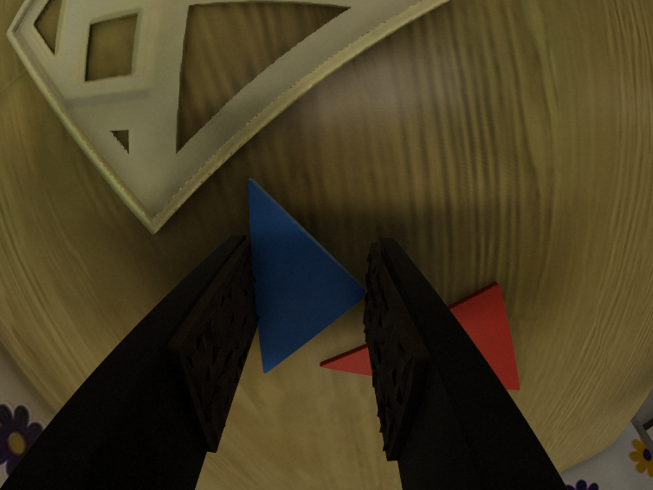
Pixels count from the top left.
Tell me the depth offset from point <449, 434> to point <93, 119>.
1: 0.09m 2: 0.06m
2: 0.06m
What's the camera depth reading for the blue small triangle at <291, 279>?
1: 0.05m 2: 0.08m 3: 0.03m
2: 0.08m
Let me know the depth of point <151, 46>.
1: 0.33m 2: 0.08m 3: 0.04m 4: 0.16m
2: 0.08m
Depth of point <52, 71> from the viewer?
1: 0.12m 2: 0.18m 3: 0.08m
3: 0.08m
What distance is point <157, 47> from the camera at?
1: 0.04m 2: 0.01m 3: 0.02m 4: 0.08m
4: 0.08m
